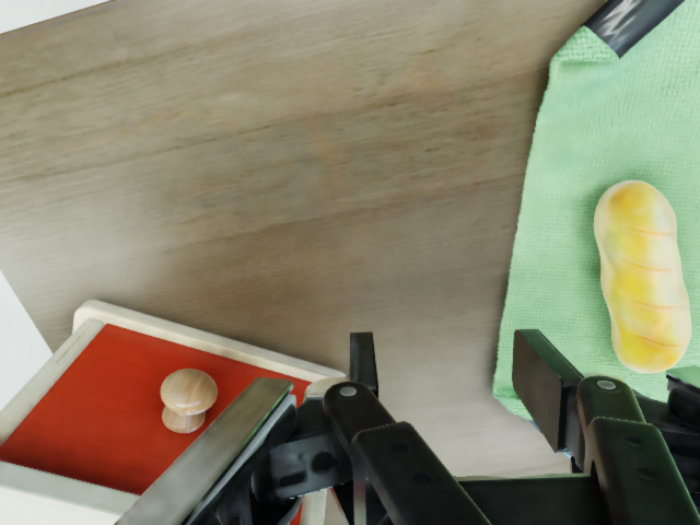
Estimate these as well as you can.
closer: the wooden box at (82, 321) or the yellow toy bread at (651, 246)	the yellow toy bread
closer: point (0, 380) or point (403, 137)	point (403, 137)
closer: point (638, 260) or point (475, 301)	point (638, 260)
